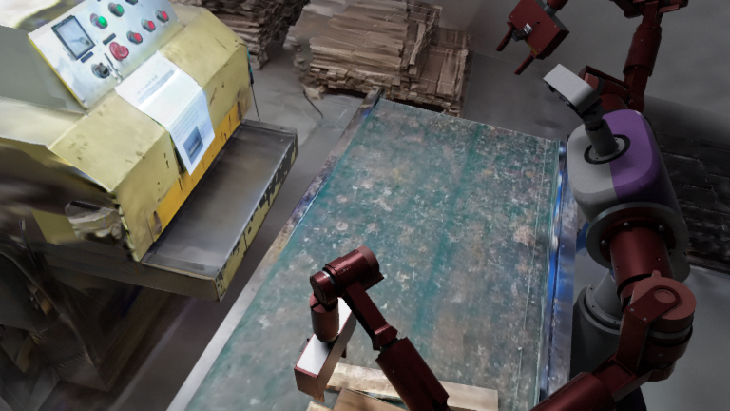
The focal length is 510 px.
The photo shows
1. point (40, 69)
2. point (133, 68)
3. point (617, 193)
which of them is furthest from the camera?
point (133, 68)

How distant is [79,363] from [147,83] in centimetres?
102.7

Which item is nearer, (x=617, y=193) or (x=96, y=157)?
(x=617, y=193)

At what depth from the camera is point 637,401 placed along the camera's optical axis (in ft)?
5.28

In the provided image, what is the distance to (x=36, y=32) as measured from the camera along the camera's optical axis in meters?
1.04

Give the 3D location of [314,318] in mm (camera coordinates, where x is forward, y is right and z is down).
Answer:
(819, -82, 182)

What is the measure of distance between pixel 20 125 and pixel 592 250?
3.966 ft

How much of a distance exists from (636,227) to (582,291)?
1.622 feet

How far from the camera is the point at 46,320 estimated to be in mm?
1441

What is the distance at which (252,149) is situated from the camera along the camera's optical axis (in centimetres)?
165.8

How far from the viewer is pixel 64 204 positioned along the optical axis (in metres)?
1.14

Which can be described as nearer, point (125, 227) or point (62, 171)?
point (62, 171)

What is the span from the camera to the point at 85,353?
64.69 inches

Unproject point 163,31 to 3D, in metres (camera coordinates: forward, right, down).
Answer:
(1.380, -0.546, -0.471)

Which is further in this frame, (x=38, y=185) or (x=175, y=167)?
(x=175, y=167)

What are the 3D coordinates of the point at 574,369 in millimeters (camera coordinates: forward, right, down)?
(1423, 587, 459)

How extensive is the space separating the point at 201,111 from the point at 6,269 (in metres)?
0.62

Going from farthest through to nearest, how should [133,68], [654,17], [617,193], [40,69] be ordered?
[654,17], [133,68], [40,69], [617,193]

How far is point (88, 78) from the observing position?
113.9cm

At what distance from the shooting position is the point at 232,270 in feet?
4.49

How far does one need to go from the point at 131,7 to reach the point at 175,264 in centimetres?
65.8

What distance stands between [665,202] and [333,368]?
2.279 ft

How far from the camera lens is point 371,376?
108.2 cm
